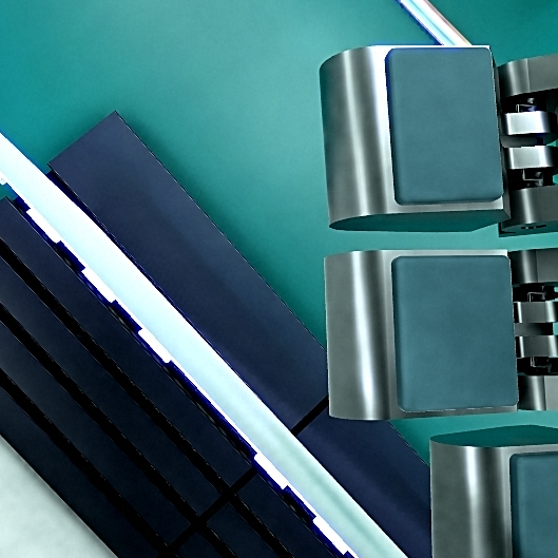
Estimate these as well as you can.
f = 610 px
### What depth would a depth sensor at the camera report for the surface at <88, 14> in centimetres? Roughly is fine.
Approximately 25 centimetres

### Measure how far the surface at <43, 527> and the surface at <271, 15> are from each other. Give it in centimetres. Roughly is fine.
Approximately 22 centimetres

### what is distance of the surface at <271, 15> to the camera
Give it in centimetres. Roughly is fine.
Approximately 26 centimetres

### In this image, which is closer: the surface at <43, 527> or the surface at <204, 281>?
The surface at <43, 527>

